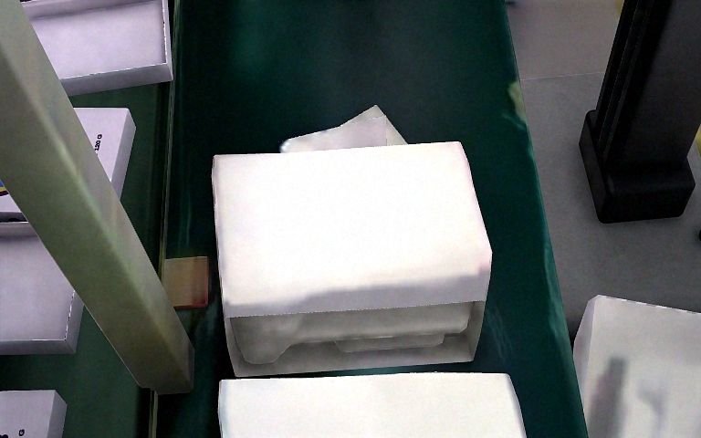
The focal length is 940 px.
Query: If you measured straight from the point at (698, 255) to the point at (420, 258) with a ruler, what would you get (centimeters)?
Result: 86.4
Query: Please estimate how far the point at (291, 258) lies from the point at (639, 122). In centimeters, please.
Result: 75.5
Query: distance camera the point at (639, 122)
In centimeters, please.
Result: 125.7
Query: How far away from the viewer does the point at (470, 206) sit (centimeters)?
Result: 67.9
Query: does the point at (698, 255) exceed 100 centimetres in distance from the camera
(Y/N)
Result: Y.
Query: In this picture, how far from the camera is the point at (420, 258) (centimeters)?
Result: 65.2
